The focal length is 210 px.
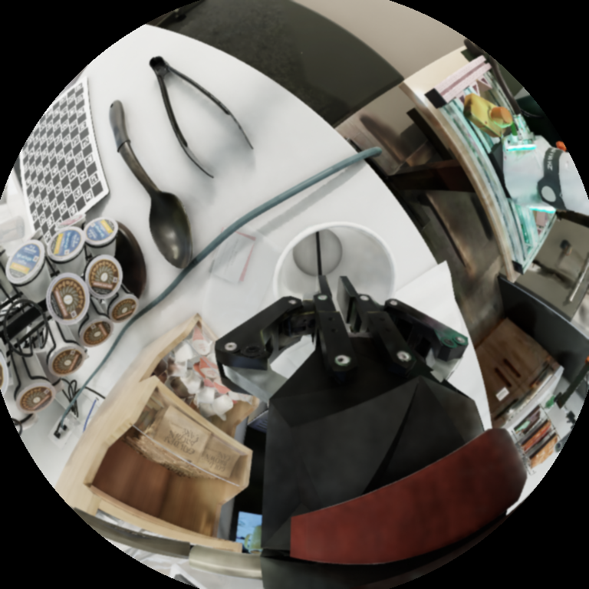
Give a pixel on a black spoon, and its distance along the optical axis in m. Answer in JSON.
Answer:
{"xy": [163, 219], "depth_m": 0.227}

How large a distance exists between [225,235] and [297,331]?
148 mm

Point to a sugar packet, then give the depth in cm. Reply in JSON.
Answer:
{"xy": [189, 431], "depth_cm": 17.5}

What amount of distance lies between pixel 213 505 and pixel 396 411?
29.8cm

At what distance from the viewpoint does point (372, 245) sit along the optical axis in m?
0.147

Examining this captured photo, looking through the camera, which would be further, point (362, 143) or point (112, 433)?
point (362, 143)

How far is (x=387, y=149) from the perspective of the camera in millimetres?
879

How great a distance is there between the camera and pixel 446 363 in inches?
3.32

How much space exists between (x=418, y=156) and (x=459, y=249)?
2.311 feet

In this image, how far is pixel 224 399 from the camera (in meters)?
0.303

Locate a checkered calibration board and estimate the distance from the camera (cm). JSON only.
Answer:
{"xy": [77, 192], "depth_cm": 17.8}

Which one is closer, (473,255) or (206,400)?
(206,400)

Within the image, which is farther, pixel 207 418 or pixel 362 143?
pixel 362 143

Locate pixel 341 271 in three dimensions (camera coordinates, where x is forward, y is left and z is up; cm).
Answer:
(22.9, -5.2, 2.5)

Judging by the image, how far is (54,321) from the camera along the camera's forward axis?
0.119 meters

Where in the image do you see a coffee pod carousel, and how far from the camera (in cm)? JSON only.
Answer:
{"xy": [55, 274], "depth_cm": 13.3}

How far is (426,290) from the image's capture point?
0.892ft

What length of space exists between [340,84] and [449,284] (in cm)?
117.4

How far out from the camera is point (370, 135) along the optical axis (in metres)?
0.852

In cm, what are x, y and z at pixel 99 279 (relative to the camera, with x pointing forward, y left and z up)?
(16.6, 21.6, 1.7)

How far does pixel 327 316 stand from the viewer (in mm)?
101
